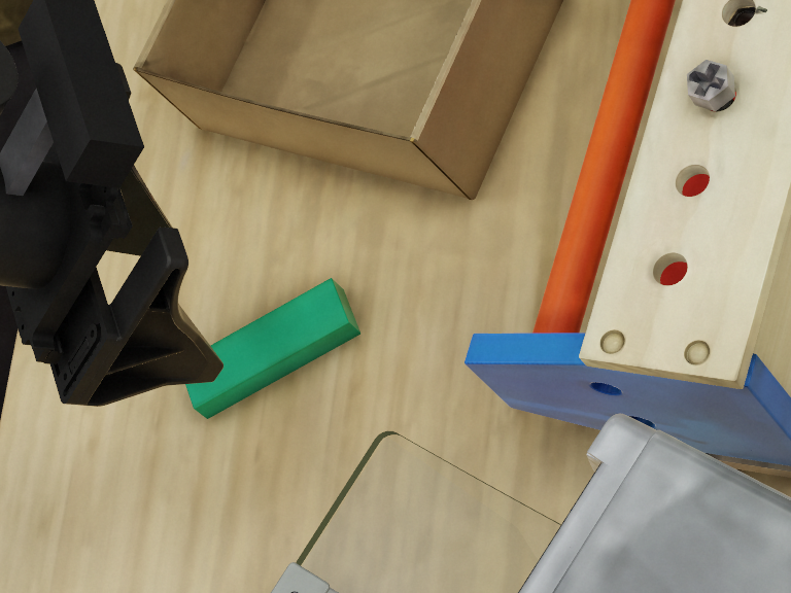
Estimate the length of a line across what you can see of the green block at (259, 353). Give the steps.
Actual size ~ 9.2 cm
Edge pixels: (188, 393), (349, 304)
Apparent size = sqrt((349 - 188)**2 + (393 - 304)**2) = 184 px
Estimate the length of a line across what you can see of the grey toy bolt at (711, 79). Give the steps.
Actual size ~ 2.1 cm
Edge pixels: (711, 60), (711, 110)
Apparent size = 110 - 60 = 50 px
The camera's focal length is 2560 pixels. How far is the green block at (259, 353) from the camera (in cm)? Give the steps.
Depth = focal length * actual size / apparent size = 2560 * 9.2 / 184 = 128.0 cm
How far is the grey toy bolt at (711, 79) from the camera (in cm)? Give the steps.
Depth = focal length * actual size / apparent size = 2560 * 2.1 / 50 = 107.5 cm
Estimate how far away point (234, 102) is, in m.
1.268
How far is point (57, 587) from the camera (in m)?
1.279
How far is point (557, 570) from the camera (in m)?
0.885
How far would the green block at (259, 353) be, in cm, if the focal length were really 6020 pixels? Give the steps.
Depth = focal length * actual size / apparent size = 6020 * 9.2 / 184 = 301.0 cm
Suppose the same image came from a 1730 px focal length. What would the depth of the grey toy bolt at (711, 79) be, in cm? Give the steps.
Depth = focal length * actual size / apparent size = 1730 * 2.1 / 50 = 72.7 cm
